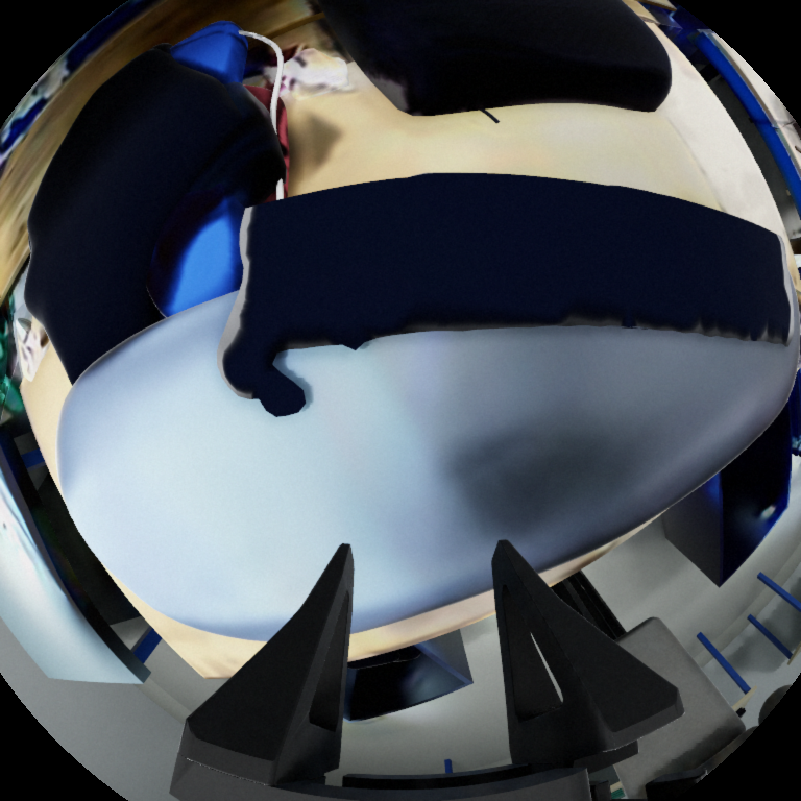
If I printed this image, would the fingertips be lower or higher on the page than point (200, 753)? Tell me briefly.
The fingertips are higher in the image.
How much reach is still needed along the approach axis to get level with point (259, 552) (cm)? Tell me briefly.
Roughly 5.1 cm.
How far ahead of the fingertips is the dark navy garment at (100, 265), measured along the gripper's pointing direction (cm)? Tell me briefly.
16.3 cm more.
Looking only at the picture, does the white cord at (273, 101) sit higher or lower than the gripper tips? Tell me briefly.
The white cord at (273, 101) is higher in the picture.
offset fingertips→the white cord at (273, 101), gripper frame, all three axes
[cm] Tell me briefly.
Looks like 12.9 cm left, 23.9 cm up and 26.0 cm forward.
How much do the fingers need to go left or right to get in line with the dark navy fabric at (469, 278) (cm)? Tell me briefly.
I'd say 2.6 cm right.
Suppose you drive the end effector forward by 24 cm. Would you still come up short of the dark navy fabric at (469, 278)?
No.
